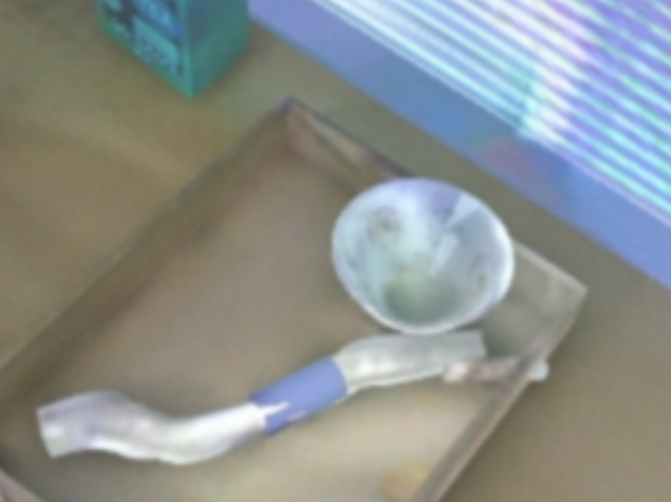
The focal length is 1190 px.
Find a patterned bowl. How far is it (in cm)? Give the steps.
Pixel: (453, 246)
Endpoints: (333, 255), (513, 255)
Size in the image = 513 - 333 = 180 px
Actual size ≈ 13.5 cm
Depth = focal length * actual size / size in the image = 1190 * 13.5 / 180 = 89.2 cm
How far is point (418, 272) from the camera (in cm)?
94.6
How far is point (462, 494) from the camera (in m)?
0.887
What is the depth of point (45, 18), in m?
1.035
